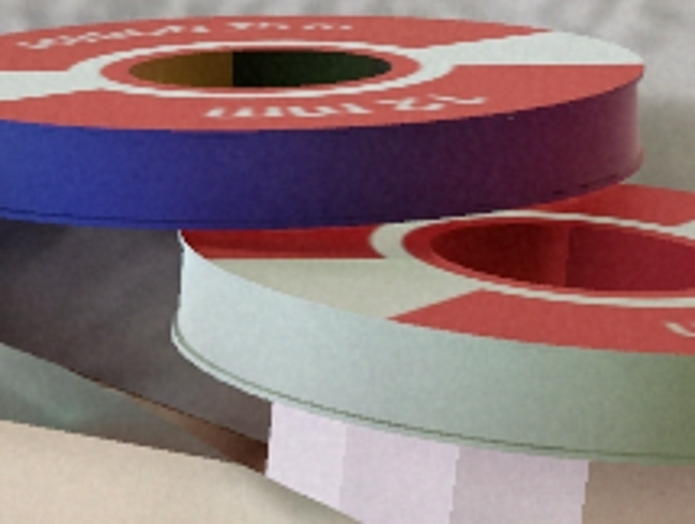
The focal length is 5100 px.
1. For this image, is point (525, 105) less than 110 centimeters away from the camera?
Yes
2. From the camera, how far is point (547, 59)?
It's about 63.8 centimeters away.
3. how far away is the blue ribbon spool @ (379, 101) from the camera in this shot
About 60.6 centimeters.
